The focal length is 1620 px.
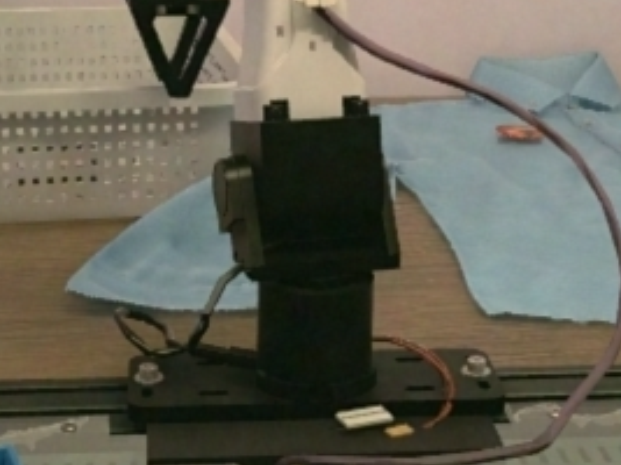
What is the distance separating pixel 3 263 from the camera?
1.108m

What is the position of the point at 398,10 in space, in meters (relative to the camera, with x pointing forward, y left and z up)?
(1.632, -0.090, 0.225)

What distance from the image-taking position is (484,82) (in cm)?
157.7

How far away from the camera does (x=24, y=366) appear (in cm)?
93.7

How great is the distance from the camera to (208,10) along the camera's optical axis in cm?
108.3

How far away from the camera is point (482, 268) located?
1.103 meters

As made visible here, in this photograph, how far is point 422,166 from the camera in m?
1.324

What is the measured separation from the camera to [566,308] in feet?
3.388

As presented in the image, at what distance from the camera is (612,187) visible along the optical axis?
1.296 metres

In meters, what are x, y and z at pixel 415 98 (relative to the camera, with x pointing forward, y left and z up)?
(1.607, -0.104, 0.133)

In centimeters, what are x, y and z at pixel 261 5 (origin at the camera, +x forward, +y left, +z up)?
(83.7, 2.5, 11.8)

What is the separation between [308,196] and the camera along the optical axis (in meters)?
0.838
